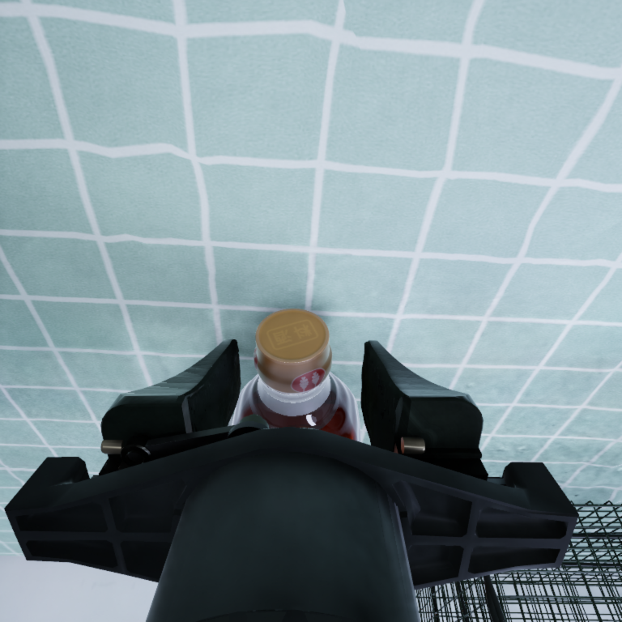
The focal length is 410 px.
| lateral correction for the spot at pixel x=89, y=361 | 125 mm left |
| claw alignment to the spot at pixel x=270, y=300 | 15 mm left, 20 mm up |
| the spot at pixel x=441, y=334 lateral position vs fingertips | 76 mm right |
